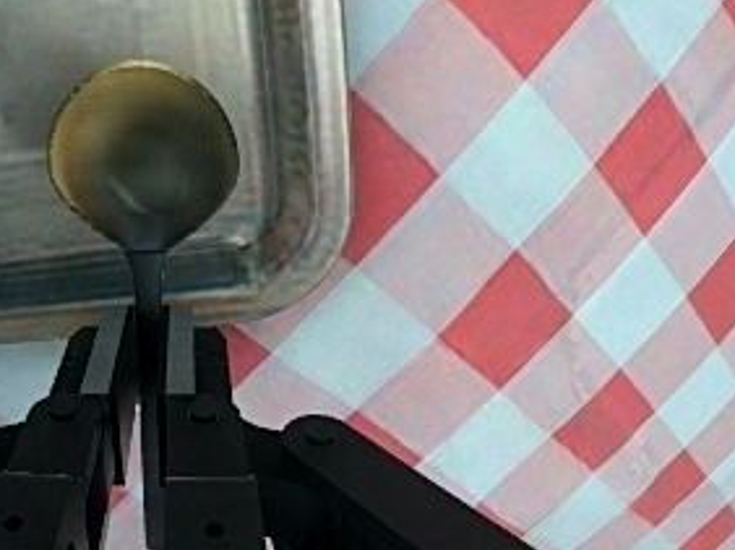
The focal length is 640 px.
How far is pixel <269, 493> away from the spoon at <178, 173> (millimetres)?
67 mm

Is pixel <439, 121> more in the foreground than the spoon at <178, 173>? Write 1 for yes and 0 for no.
0

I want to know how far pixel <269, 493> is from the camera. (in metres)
0.097 m

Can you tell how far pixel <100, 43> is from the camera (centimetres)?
15.4 cm

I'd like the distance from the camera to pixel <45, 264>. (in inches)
6.9 in

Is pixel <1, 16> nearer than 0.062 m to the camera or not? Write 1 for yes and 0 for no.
0

